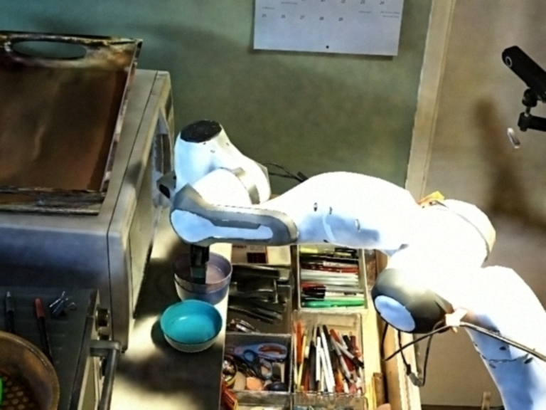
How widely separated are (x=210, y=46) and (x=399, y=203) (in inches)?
35.45

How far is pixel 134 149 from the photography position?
1.923 m

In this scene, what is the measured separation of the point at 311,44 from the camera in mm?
2206

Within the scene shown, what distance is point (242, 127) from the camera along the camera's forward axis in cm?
237.7

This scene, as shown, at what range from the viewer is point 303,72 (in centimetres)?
228.0

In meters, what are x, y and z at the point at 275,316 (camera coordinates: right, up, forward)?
(0.005, -0.242, 2.275)

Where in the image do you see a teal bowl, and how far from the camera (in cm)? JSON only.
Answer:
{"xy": [193, 319], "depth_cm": 200.9}

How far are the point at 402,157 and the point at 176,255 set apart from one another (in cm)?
60.3

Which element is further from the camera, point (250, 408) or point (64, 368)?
point (250, 408)

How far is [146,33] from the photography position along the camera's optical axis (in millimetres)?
2227

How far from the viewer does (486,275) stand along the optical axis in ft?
4.749

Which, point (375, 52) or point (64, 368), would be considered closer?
point (64, 368)

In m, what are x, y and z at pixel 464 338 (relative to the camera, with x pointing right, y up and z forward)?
(0.531, -0.369, 2.905)

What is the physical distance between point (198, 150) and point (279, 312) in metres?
0.677

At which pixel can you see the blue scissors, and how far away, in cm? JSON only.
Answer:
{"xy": [258, 348], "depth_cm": 220.8}

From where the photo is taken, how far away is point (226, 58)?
2262 millimetres

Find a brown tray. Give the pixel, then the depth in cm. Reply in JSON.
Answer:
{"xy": [68, 149], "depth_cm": 190.9}

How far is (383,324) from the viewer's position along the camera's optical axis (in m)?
2.290

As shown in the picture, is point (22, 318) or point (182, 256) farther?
point (182, 256)

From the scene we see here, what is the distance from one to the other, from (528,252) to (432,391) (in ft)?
1.878
